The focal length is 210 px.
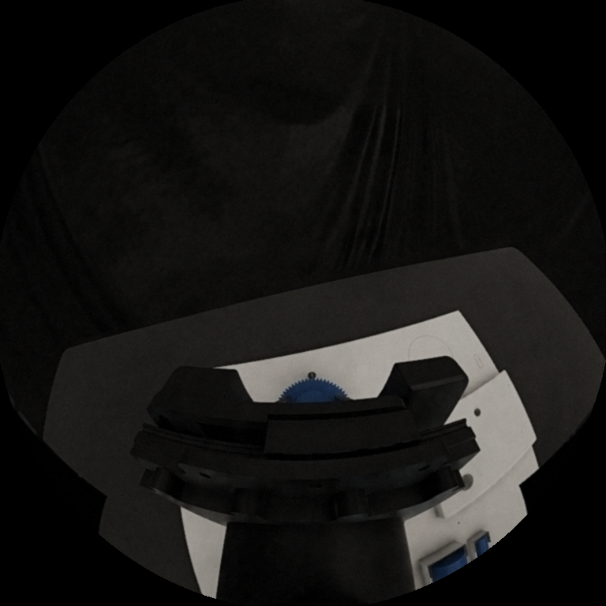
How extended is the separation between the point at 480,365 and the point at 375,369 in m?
0.145

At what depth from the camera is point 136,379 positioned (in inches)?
8.34

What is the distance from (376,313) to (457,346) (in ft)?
0.386

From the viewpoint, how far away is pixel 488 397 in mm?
151

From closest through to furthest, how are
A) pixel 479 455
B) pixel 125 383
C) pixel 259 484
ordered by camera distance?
pixel 259 484
pixel 479 455
pixel 125 383

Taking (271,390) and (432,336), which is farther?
(432,336)

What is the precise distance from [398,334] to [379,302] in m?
0.061

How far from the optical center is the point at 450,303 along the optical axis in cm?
27.1

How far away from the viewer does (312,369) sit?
0.215 m

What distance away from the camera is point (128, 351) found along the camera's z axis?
24.3cm

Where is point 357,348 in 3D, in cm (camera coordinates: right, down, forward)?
(6.0, 5.1, 22.9)

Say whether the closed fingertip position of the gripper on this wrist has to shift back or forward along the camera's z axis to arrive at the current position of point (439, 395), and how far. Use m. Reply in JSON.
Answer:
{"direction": "back", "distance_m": 0.108}

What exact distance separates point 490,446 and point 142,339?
46.1 cm

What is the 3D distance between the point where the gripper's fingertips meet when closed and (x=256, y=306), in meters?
0.171

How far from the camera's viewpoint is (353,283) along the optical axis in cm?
31.1

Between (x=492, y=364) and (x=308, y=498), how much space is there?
0.291m

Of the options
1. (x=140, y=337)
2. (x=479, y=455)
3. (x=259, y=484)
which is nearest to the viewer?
(x=259, y=484)

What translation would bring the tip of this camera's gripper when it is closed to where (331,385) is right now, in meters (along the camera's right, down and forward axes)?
(0.017, -0.005, 0.016)

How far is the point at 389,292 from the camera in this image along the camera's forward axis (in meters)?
0.294

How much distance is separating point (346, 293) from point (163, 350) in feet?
0.891

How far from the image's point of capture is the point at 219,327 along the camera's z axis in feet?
0.880

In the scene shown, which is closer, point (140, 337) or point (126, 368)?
point (126, 368)

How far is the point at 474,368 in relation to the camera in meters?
0.191

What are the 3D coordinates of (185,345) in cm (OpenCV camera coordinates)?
(-15.8, 5.6, 25.1)

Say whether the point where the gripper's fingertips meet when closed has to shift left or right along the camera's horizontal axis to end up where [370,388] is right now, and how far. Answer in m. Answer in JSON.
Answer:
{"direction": "right", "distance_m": 0.061}

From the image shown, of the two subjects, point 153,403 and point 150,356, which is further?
point 150,356

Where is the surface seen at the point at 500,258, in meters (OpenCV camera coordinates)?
(0.482, -0.109, 0.351)
